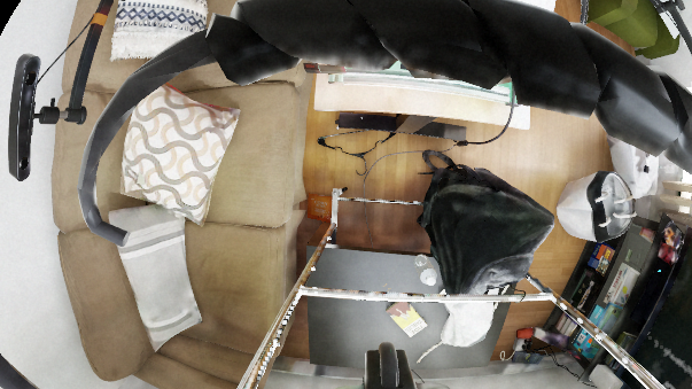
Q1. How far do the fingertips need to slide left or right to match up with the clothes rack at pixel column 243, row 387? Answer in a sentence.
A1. Taken left-right from the claw, the clothes rack at pixel column 243, row 387 is located 177mm left.

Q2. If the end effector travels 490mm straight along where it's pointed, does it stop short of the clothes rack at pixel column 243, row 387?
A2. nope

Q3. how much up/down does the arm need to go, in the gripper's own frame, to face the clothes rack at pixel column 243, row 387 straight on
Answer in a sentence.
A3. The up/down offset of the clothes rack at pixel column 243, row 387 from the tool axis, in the gripper frame, is 156mm down.

